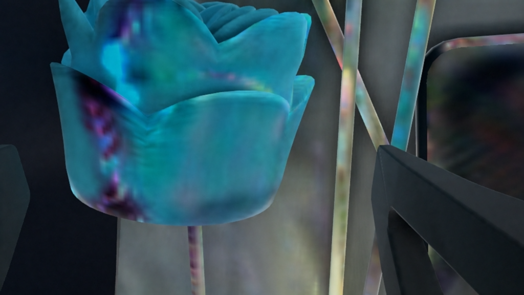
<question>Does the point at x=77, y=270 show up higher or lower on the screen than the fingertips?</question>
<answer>Lower</answer>
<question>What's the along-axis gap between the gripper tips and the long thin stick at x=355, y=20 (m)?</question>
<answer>~0.044 metres</answer>
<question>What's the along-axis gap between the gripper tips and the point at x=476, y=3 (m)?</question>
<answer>~0.050 metres</answer>
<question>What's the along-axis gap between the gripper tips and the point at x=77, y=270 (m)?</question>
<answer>~0.077 metres</answer>
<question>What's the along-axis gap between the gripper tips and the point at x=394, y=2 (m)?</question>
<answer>~0.054 metres</answer>
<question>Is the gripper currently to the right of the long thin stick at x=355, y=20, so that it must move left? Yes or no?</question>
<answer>No</answer>
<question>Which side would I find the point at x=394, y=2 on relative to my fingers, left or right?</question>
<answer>Right</answer>
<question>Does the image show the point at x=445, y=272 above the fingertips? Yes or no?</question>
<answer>No</answer>
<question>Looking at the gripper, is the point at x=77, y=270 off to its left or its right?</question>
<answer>Left</answer>
